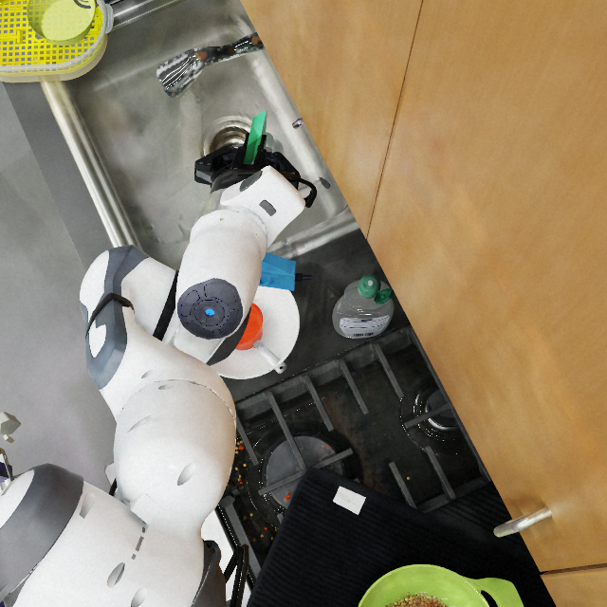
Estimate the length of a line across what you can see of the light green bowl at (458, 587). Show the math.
Actual size: about 18.5 cm
Opposite edges: (371, 585), (513, 585)
Size in pixels = 513 - 371 = 142 px
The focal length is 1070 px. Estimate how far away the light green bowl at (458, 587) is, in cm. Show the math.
Distance from the camera = focal length * actual size / size in pixels = 1070 * 18.5 / 142 = 139.4 cm
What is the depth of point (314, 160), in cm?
187.8
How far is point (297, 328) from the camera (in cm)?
160.1
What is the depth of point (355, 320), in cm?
155.5
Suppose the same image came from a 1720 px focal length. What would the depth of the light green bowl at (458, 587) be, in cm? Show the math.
Distance from the camera = focal length * actual size / size in pixels = 1720 * 18.5 / 142 = 224.1 cm
